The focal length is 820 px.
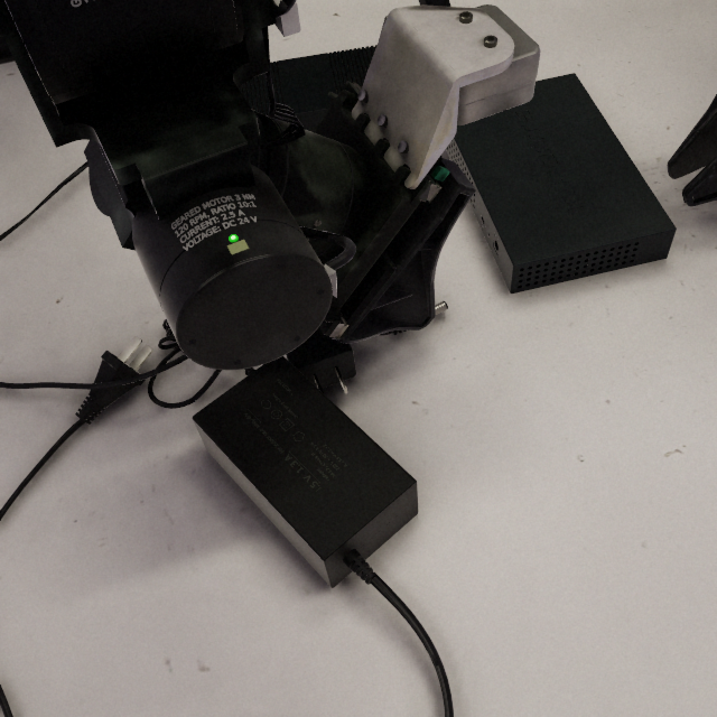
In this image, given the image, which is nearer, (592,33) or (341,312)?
(341,312)

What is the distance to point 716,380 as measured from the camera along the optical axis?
0.446 meters

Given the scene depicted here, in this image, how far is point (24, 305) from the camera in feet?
1.702

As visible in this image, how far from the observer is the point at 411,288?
0.432 m

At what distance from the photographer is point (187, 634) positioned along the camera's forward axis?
387 millimetres

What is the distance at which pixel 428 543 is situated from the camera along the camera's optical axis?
1.327 feet

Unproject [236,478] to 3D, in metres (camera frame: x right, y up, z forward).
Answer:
(-0.062, -0.062, 0.420)

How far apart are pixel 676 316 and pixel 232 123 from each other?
30.8cm

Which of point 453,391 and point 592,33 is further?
point 592,33

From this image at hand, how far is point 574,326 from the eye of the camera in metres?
0.475

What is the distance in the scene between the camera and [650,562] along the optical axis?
390 mm

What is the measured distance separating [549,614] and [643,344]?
0.169 m

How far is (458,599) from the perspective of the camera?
1.269ft

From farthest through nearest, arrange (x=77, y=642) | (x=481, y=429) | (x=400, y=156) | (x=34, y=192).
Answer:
(x=34, y=192), (x=481, y=429), (x=77, y=642), (x=400, y=156)

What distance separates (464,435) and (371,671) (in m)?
0.132

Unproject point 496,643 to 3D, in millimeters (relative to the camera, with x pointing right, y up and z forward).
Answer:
(63, -130, 374)

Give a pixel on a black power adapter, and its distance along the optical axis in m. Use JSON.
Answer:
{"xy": [303, 447], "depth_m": 0.400}

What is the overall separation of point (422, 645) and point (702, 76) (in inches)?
18.14
